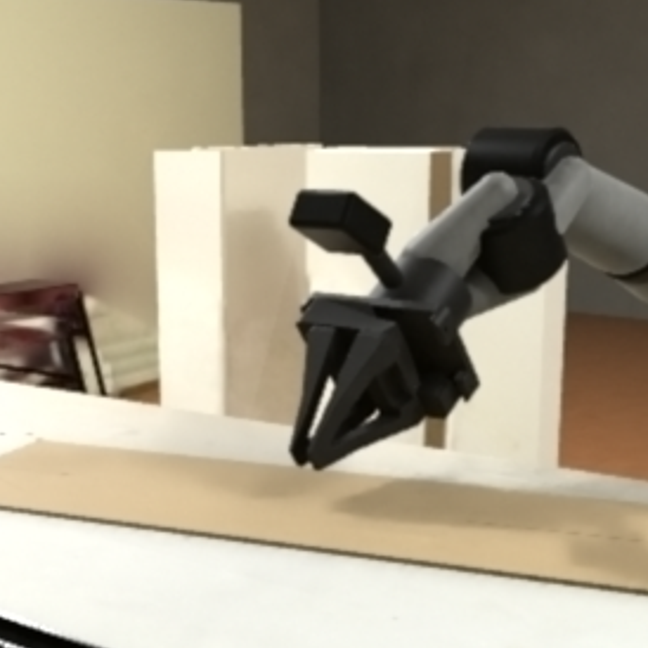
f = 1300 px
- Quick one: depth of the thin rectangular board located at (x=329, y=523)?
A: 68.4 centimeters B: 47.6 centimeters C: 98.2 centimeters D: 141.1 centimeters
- A: 68.4 centimeters
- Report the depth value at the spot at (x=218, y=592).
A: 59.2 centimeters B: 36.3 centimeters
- A: 59.2 centimeters
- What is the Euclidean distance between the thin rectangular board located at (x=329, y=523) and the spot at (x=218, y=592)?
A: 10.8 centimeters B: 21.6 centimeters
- A: 10.8 centimeters
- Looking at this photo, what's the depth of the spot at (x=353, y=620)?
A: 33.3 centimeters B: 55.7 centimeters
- B: 55.7 centimeters
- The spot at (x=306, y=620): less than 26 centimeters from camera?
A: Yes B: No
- B: No
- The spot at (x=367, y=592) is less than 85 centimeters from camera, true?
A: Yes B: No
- A: Yes
